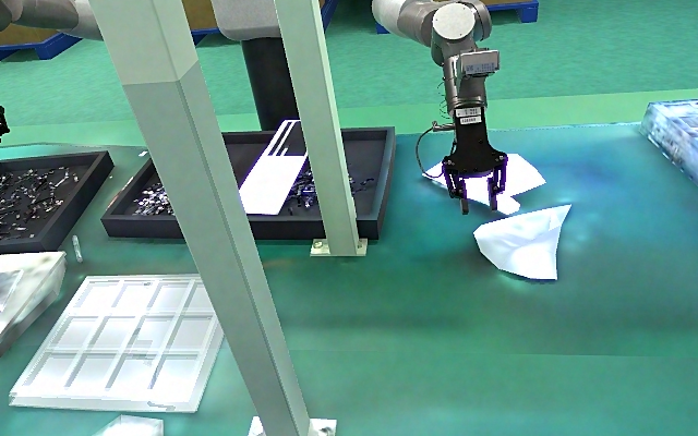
real distance the folded white paper at pixel (510, 241) to the grey metal post at pixel (309, 62) (cm):
38.3
the long white strip at pixel (283, 166) depth from viewpoint (cm):
91.5
3D distance between the long white strip at pixel (283, 166) and pixel (0, 300) (cm):
46.8
proximity winner the folded white paper at pixel (510, 241) vs the grey metal post at pixel (309, 62):
grey metal post
measured depth of pixel (259, 37) (cm):
102.8
pixel (416, 358) camera range (cm):
60.4
pixel (567, 384) camera range (cm):
55.5
